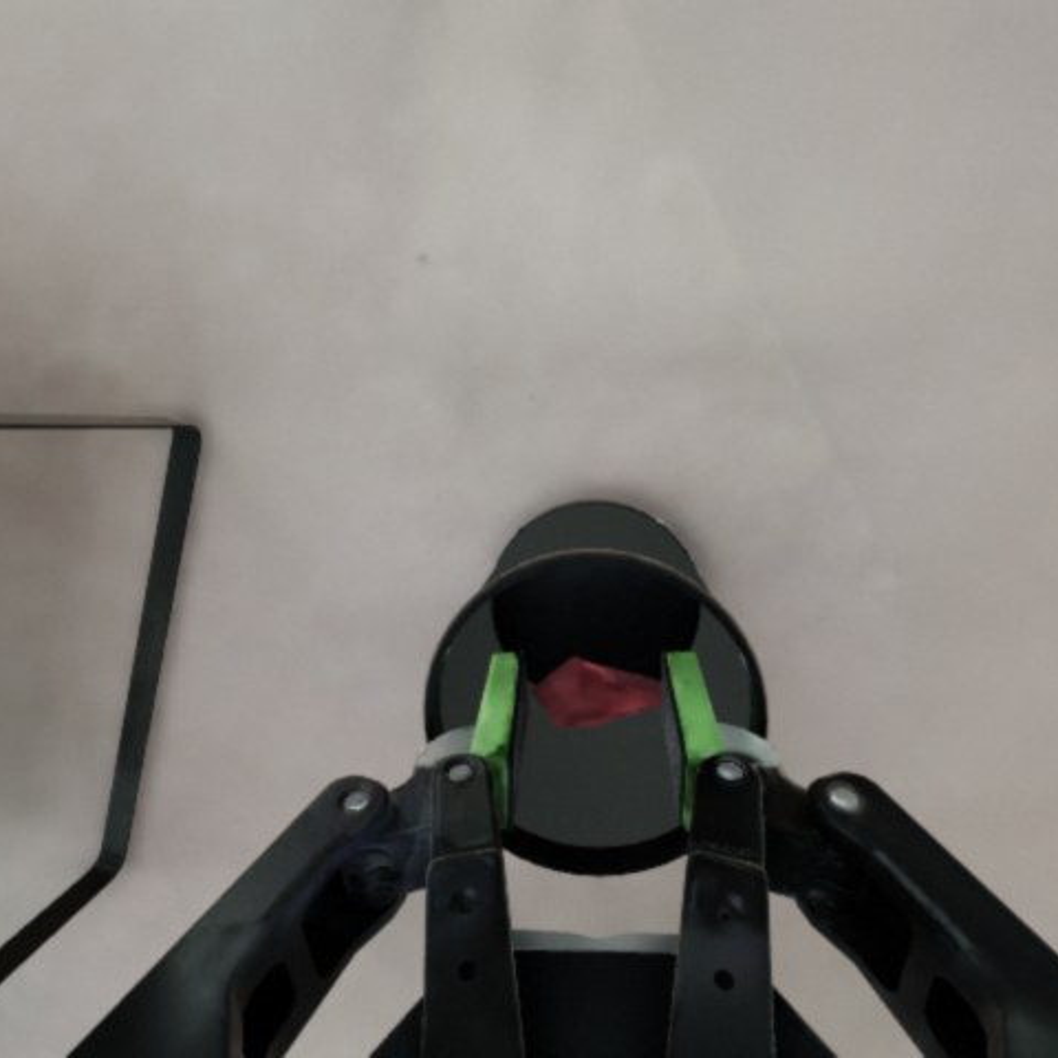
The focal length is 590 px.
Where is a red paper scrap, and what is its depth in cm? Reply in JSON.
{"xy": [607, 702], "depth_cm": 16.4}
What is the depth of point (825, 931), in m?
0.106
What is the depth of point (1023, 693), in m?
0.226
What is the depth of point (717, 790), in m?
0.107
